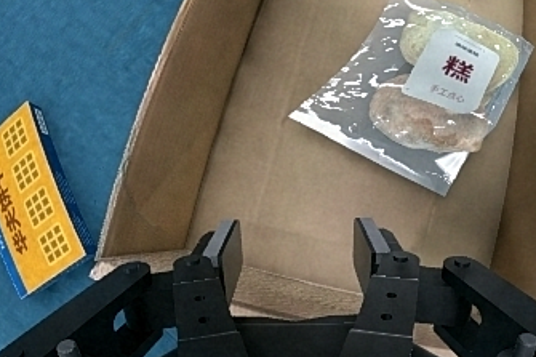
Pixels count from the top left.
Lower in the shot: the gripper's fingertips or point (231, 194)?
The gripper's fingertips
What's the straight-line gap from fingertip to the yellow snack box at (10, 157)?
309 millimetres
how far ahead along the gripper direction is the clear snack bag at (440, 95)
137 millimetres
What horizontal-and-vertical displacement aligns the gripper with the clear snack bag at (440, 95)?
Right 109 millimetres, then up 59 millimetres
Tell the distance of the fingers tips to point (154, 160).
124 millimetres
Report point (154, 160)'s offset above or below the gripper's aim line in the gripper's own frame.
Up 19 millimetres
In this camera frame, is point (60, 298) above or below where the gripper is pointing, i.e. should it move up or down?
Down
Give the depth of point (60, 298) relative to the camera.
301 millimetres
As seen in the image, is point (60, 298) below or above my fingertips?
Below
